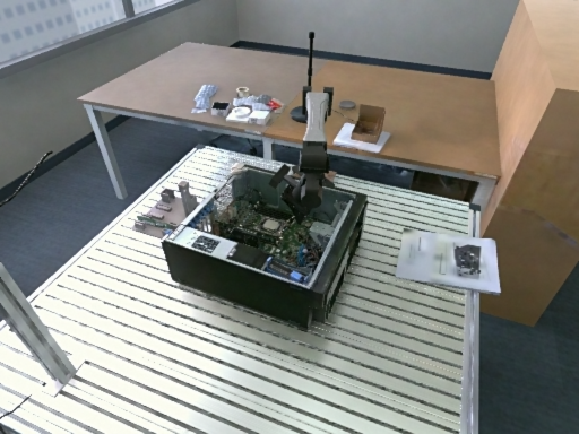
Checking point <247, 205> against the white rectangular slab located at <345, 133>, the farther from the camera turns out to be the white rectangular slab located at <345, 133>.
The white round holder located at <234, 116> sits 209 centimeters from the camera.
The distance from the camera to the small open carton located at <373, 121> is 198 centimeters.
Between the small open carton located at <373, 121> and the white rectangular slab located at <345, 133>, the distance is 16 centimeters.
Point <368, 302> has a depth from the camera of 109 centimeters.
